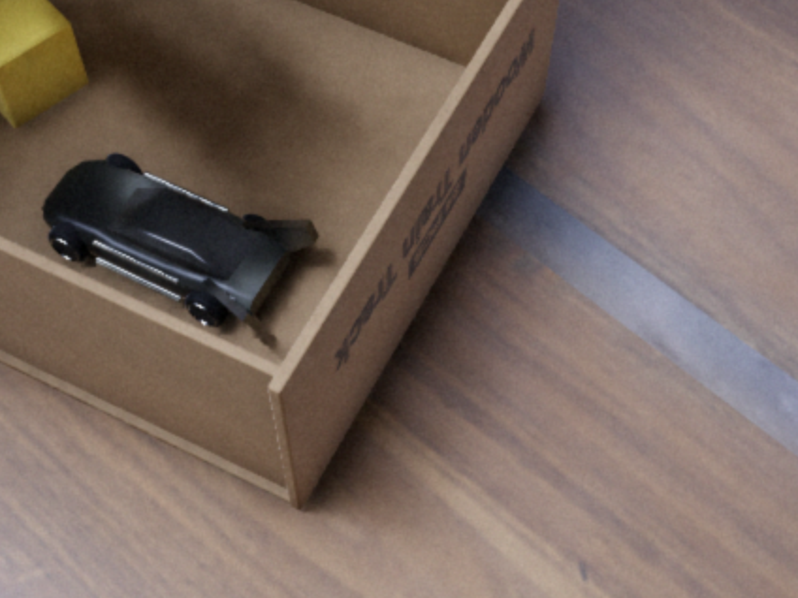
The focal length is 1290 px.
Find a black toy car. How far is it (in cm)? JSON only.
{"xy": [162, 215], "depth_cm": 33.5}
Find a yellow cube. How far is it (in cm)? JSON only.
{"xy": [12, 76], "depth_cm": 35.5}
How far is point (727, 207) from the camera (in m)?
0.360
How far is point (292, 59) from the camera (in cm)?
38.1
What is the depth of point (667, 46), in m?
0.385
